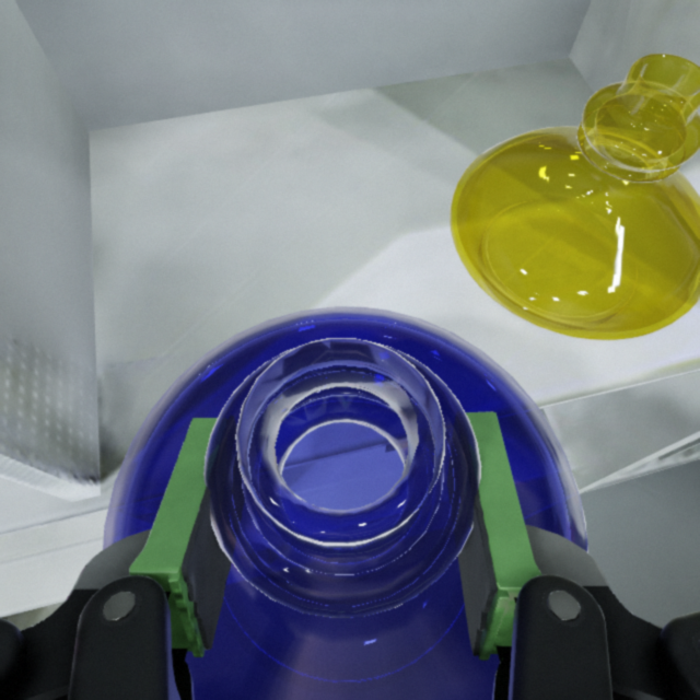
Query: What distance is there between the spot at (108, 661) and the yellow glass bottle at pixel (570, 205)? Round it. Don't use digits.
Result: Twenty-five centimetres.
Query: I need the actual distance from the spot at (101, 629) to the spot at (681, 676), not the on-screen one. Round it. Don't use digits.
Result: Eight centimetres.
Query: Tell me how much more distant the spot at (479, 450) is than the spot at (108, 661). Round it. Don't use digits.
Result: Three centimetres.
